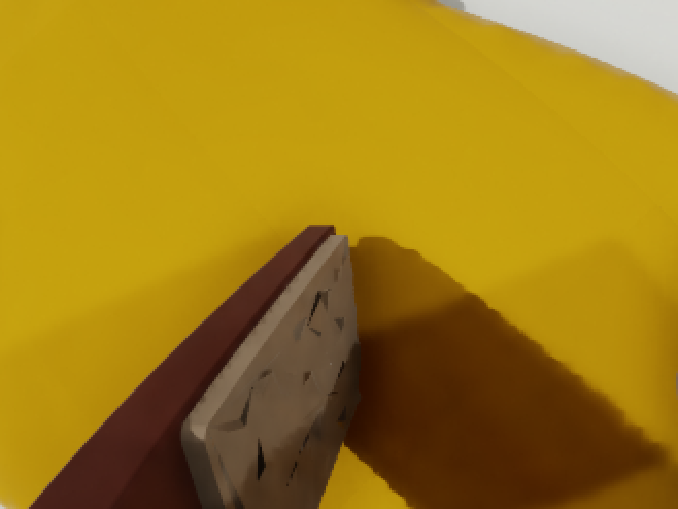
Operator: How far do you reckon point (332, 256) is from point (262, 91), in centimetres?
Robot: 3.6 centimeters
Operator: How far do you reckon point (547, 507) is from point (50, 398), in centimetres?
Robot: 7.7 centimeters
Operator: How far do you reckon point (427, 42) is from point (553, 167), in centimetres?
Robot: 3.0 centimeters
